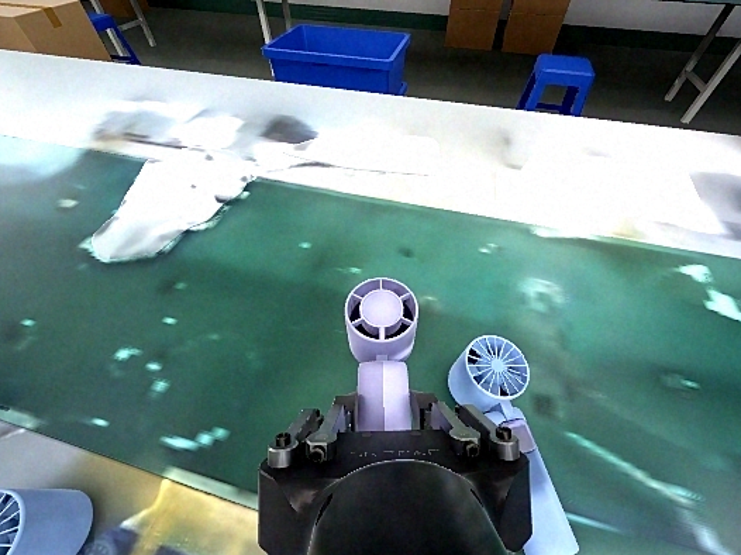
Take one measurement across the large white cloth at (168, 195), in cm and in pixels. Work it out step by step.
Actual span ≈ 23.9 cm
Edges: (91, 244), (236, 153)
Span in the image = √((236 − 91)² + (244 − 153)²) = 171 px
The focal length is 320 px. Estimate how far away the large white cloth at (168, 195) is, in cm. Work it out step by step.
Depth = focal length × actual span / span in the image = 320 × 23.9 / 171 = 44.7 cm
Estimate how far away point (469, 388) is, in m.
0.26
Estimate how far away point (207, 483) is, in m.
0.26
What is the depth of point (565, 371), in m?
0.32
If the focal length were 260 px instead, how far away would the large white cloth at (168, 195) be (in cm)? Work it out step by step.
Depth = focal length × actual span / span in the image = 260 × 23.9 / 171 = 36.3 cm
